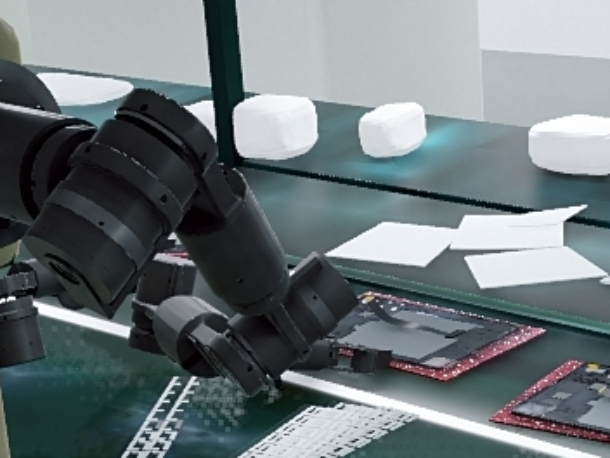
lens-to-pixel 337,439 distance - 6 feet
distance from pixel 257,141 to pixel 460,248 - 2 feet
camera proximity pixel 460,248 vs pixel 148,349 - pixel 148,349
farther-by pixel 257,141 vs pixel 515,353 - 3 feet
